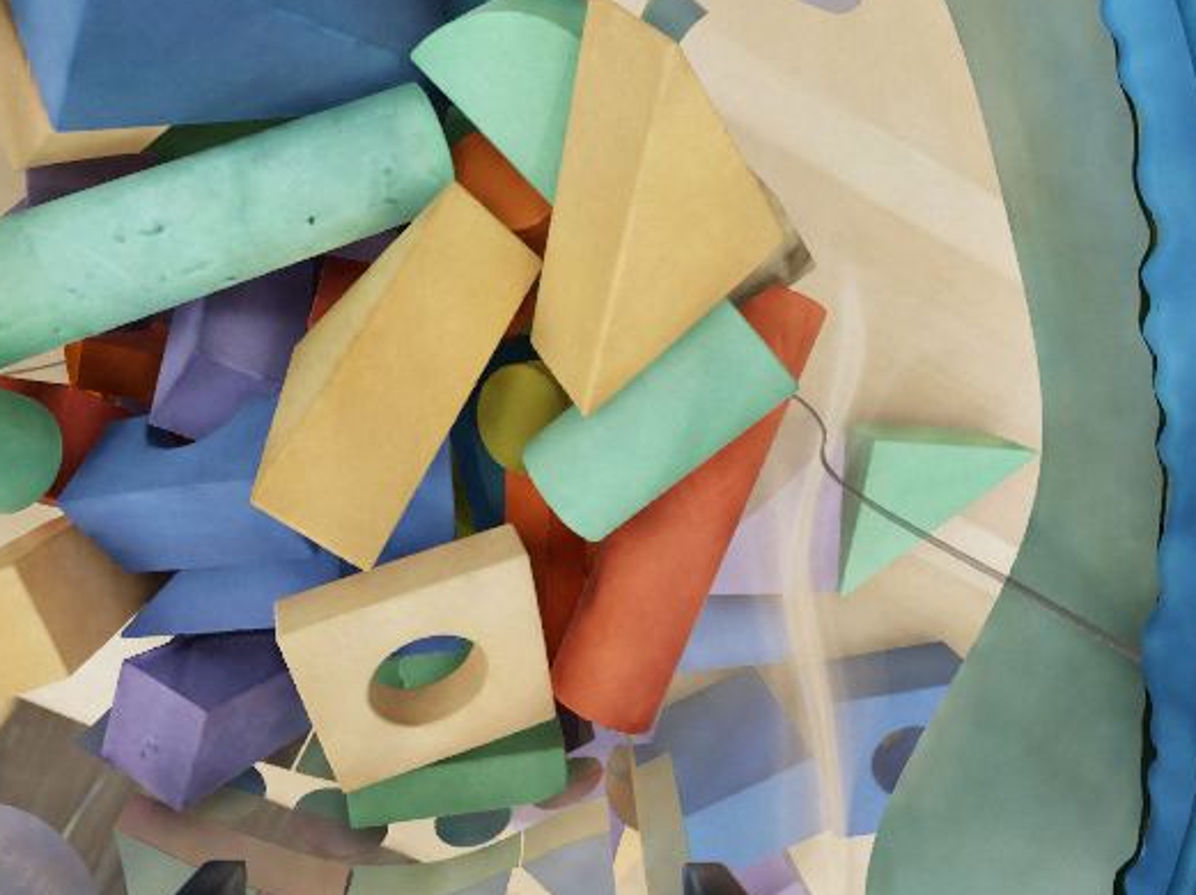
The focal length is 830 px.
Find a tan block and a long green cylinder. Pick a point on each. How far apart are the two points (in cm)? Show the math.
Tan block: pixel (494, 588), depth: about 24.1 cm
Long green cylinder: pixel (230, 228), depth: about 22.8 cm
Gap in the image plane: about 12.5 cm
Depth gap = 24.1 - 22.8 = 1.3 cm
Distance = sqrt(gap in the image plane^2 + depth gap^2) = sqrt(12.5^2 + 1.3^2) = 12.6 cm
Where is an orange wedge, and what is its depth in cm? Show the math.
Position in the image: (618, 246)
Edge pixels: (555, 197), (787, 237)
Size in pixels = sqrt((787 - 555)^2 + (237 - 197)^2) = 235 px
Real size: about 6.2 cm
Depth = focal length * real size / size in pixels = 830 * 6.2 / 235 = 21.9 cm
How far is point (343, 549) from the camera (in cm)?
21.2
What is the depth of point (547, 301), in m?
0.24
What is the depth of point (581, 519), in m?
0.24
